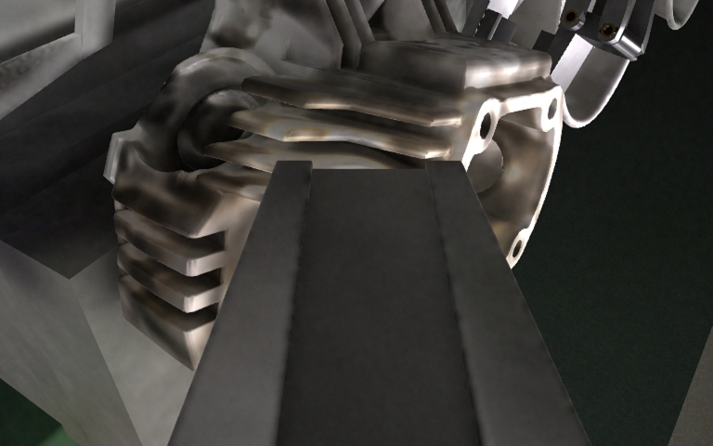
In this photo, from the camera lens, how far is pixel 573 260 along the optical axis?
4.632ft

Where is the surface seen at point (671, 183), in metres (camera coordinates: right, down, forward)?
(0.761, -0.095, 1.607)

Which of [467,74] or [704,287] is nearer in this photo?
[467,74]

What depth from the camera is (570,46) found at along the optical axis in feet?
0.958

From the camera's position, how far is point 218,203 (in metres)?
0.177

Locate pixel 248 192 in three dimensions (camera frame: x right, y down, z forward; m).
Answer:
(-0.028, -0.008, 0.173)

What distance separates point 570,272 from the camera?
1383 mm

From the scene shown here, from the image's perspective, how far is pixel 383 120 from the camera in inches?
7.08

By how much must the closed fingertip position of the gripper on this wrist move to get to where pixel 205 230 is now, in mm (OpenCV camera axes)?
(-42, -1, 95)

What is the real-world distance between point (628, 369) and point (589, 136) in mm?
806

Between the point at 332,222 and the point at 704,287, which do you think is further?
the point at 704,287

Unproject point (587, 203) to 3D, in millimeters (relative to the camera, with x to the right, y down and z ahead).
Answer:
(543, -47, 1567)

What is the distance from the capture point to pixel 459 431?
45 millimetres

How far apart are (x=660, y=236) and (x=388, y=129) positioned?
1.437 metres

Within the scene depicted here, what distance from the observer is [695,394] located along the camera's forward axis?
1.129 meters

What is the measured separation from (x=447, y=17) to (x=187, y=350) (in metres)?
0.149

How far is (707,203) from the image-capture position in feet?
5.048

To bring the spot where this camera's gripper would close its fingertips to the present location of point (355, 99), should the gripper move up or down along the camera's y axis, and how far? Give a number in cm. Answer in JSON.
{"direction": "up", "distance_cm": 3.4}

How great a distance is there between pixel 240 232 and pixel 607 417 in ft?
3.507

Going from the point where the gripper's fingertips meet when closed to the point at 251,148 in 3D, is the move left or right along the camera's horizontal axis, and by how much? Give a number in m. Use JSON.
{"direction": "left", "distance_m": 0.029}

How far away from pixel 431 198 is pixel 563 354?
1.224 m

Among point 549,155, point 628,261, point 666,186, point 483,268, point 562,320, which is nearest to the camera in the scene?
point 483,268

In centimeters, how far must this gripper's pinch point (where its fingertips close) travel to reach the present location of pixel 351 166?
8.6

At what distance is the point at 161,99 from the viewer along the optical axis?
206mm

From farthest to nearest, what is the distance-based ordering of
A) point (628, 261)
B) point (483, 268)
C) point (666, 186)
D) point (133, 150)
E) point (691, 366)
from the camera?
point (666, 186), point (628, 261), point (691, 366), point (133, 150), point (483, 268)

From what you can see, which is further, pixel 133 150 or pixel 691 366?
pixel 691 366

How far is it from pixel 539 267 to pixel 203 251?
51.03 inches
